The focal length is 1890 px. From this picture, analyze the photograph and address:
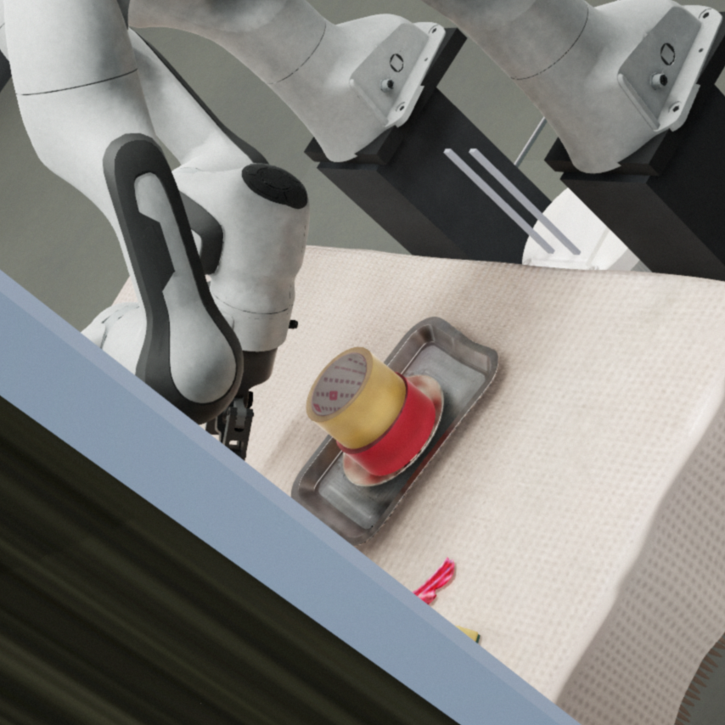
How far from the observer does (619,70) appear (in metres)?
1.94

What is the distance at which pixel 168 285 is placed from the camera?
164.7 cm

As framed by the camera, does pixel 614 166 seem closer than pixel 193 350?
No

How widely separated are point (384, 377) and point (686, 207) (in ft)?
1.23

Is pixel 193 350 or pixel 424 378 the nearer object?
pixel 193 350

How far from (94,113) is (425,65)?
2.743 feet

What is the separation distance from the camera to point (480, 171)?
247.6 cm

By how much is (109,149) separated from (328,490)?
1.793 ft

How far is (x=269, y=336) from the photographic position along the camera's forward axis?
1.94 meters

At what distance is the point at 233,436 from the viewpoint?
6.423 ft

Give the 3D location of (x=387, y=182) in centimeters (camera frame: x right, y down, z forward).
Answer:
(3.2, -22.8, 240.2)

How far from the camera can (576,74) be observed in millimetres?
1935

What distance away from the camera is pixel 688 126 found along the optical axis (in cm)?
197.8

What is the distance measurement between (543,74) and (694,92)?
0.17 metres

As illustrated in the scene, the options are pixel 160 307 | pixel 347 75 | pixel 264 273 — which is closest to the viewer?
pixel 160 307

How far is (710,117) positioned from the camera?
2.01 metres

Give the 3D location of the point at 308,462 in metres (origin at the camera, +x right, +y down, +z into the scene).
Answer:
(-0.059, 0.109, 2.071)
